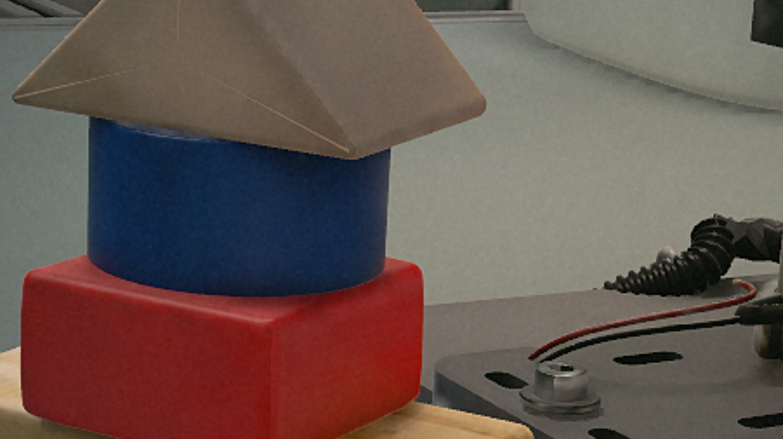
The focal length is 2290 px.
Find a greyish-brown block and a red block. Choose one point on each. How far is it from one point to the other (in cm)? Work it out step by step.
Greyish-brown block: pixel (296, 84), depth ≈ 21.2 cm
Red block: pixel (327, 356), depth ≈ 22.5 cm
Offset in the image plane ≈ 2.5 cm
Depth offset = 22.5 − 21.2 = 1.3 cm
Straight-line distance = √(offset in the image plane² + depth offset²) = √(2.5² + 1.3²) = 2.8 cm
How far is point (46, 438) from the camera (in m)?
0.233
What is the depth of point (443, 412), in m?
0.243
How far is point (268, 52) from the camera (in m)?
0.212
